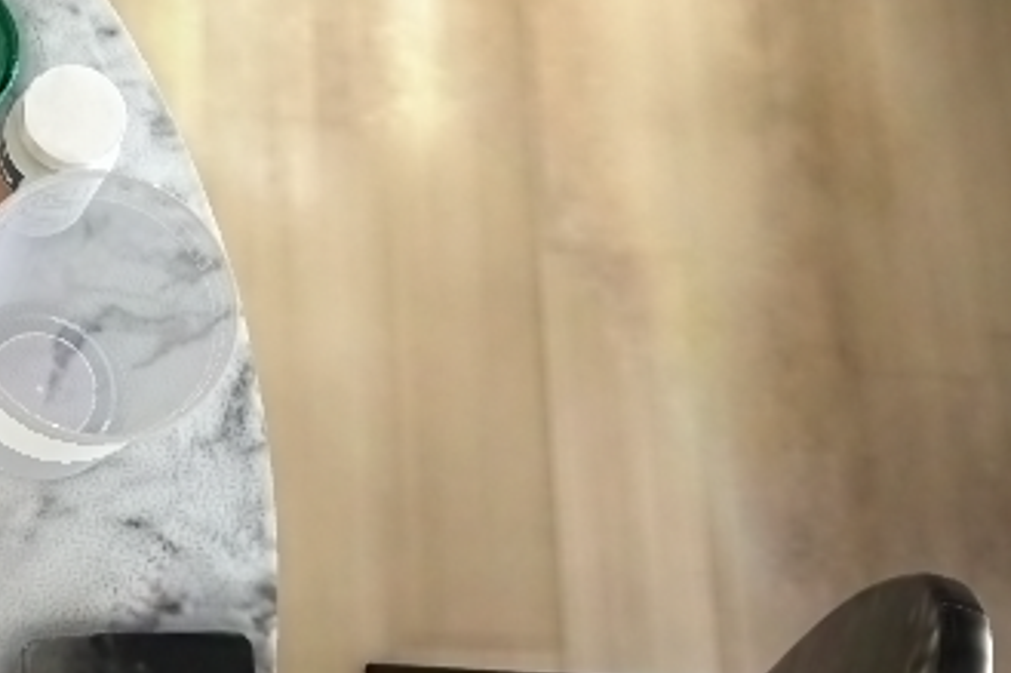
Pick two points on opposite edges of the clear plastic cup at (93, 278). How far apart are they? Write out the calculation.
Real size ≈ 12.9 cm
Endpoints: (93, 169), (93, 464)
Size in the image = 464 - 169 = 295 px
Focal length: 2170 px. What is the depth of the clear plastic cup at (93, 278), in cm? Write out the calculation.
Distance = focal length * real size / size in the image = 2170 * 12.9 / 295 = 94.9 cm
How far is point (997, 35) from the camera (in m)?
2.170
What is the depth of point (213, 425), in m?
1.026
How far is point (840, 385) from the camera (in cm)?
198.8
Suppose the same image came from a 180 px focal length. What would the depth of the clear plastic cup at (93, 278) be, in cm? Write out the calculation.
Distance = focal length * real size / size in the image = 180 * 12.9 / 295 = 7.9 cm
